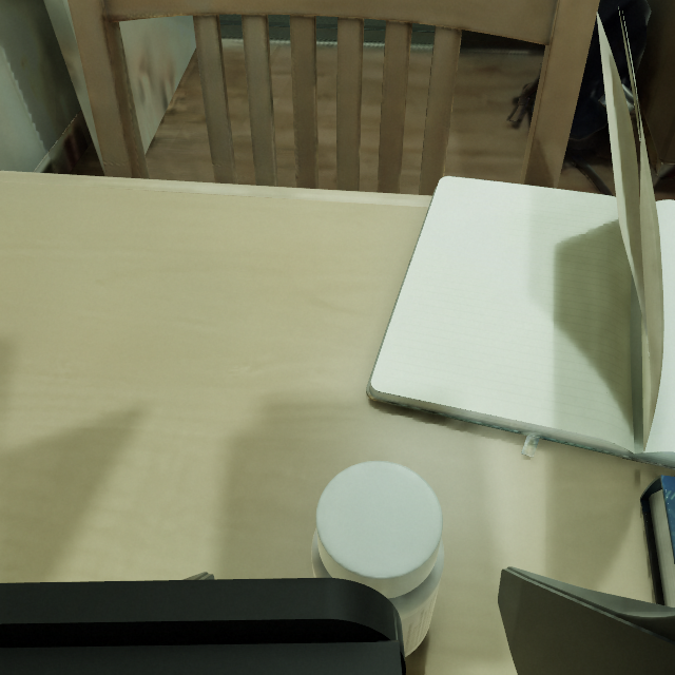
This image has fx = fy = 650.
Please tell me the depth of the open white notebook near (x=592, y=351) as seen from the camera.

Approximately 14.6 in

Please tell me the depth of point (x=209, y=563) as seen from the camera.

Approximately 12.2 in

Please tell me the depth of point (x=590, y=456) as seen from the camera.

Approximately 13.5 in

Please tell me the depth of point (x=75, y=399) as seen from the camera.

Approximately 14.8 in

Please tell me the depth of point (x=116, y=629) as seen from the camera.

Approximately 1.5 in

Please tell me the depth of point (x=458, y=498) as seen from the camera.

Approximately 12.9 in

